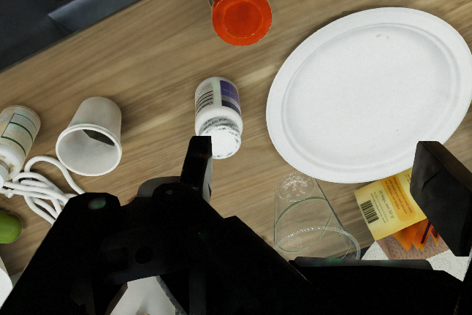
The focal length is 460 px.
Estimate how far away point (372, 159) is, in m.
0.54
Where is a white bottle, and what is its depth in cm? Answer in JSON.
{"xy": [19, 120], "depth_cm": 46.6}
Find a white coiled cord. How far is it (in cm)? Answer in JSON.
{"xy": [48, 191], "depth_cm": 52.3}
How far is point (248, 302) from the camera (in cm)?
8.2
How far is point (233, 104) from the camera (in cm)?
44.4
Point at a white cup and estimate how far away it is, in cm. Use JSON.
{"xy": [80, 156], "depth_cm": 47.2}
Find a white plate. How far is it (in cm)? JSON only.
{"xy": [335, 122], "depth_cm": 51.7}
